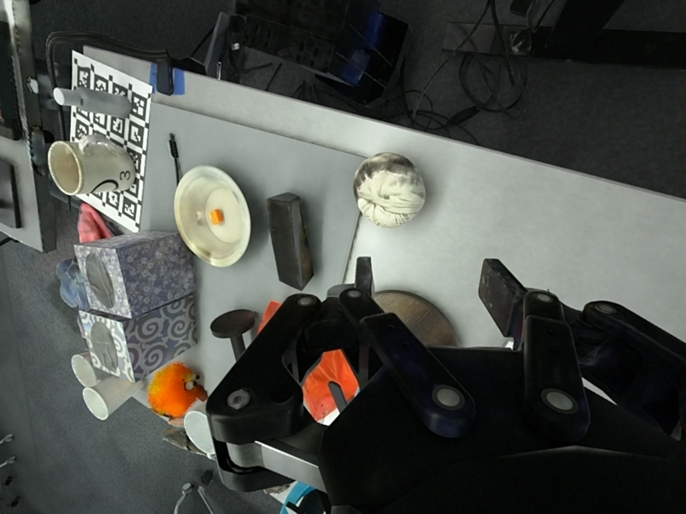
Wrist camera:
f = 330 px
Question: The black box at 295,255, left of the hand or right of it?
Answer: Left

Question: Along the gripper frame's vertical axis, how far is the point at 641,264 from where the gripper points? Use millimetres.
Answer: Down by 66 millimetres

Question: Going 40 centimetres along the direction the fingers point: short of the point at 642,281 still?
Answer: No

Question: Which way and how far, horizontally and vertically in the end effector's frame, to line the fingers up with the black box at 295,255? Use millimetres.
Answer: Left by 123 millimetres / down by 100 millimetres

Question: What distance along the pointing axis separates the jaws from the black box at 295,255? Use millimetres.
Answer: Approximately 247 millimetres

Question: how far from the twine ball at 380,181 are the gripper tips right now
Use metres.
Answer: Approximately 0.209 metres

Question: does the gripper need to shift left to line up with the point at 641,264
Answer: No

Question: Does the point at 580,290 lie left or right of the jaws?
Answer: Right

